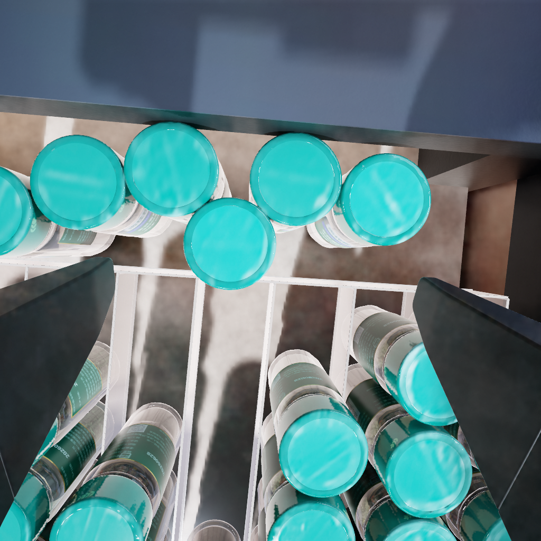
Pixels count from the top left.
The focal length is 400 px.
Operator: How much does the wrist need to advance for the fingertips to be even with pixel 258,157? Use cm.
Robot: Roughly 7.9 cm ahead of the tips.
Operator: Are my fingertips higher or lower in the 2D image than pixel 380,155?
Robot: The fingertips are lower in the 2D image.
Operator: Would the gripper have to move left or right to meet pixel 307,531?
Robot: My answer: right.
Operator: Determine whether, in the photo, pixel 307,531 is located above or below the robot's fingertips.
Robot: Pixel 307,531 appears below the robot's fingertips in the photo.
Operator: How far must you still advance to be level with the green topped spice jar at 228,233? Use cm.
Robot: Close to 6.5 cm.
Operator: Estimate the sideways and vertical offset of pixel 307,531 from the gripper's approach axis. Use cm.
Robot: It's 1.8 cm to the right and 13.4 cm down in the gripper's frame.
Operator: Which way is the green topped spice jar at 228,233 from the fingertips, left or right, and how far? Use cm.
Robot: 1.6 cm to the left or so.
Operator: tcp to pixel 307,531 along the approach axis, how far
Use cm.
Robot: Roughly 0.9 cm.
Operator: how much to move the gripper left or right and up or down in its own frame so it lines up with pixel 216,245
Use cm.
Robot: To center pixel 216,245 on the tool axis, the gripper moves 2.1 cm to the left and 1.4 cm down.
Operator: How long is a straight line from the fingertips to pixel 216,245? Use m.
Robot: My estimate: 0.068 m.
